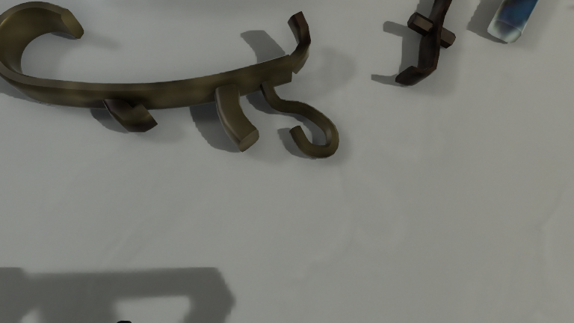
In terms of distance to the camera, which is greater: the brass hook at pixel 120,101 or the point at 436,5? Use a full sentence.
Given the brass hook at pixel 120,101 and the point at 436,5, the farther one from the lens is the point at 436,5.

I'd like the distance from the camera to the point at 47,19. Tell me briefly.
The scene depth at the point at 47,19 is 19.0 centimetres.

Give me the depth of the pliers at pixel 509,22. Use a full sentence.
The pliers at pixel 509,22 are at a depth of 19.6 centimetres.

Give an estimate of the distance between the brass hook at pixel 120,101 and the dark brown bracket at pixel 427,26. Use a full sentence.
The brass hook at pixel 120,101 and the dark brown bracket at pixel 427,26 sit about 14.7 centimetres from each other.

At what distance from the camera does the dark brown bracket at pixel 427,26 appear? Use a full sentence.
Looking through the camera, the dark brown bracket at pixel 427,26 is about 19.6 centimetres away.

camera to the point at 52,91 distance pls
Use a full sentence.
The point at 52,91 appears at a camera distance of 17.5 centimetres.

